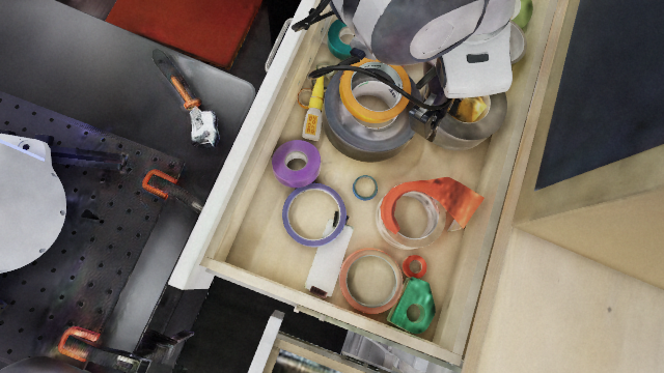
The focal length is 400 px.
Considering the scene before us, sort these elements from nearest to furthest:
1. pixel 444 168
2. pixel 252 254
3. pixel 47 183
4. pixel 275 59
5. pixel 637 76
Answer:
pixel 637 76, pixel 47 183, pixel 275 59, pixel 252 254, pixel 444 168

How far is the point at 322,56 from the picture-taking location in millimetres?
661

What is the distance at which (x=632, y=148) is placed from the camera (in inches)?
12.22

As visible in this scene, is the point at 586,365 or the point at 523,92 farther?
the point at 523,92

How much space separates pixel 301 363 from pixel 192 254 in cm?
27.6

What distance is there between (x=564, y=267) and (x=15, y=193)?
60.3 cm

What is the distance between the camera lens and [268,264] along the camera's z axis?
22.58 inches

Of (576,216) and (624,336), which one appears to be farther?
(624,336)

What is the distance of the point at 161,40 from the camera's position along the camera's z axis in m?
1.38

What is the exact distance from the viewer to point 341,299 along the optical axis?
57.0 centimetres

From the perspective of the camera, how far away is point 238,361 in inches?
47.20

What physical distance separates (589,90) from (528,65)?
23.4cm

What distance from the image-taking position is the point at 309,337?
4.041 ft

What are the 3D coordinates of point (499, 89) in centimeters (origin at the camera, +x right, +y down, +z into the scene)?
(16.6, -9.6, 39.3)

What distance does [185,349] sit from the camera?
3.919 ft

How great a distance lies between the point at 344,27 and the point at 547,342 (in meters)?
0.53

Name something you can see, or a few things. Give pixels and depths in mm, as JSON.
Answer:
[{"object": "orange tape roll", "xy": [383, 116], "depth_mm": 572}, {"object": "blue tape roll", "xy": [297, 193], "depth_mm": 586}, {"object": "flat white rectangle", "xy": [335, 250], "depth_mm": 584}, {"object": "red tape dispenser", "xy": [386, 222], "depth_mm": 548}, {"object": "small green dispenser", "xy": [411, 286], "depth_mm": 558}]

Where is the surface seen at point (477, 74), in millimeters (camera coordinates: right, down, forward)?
(143, -110, 389)
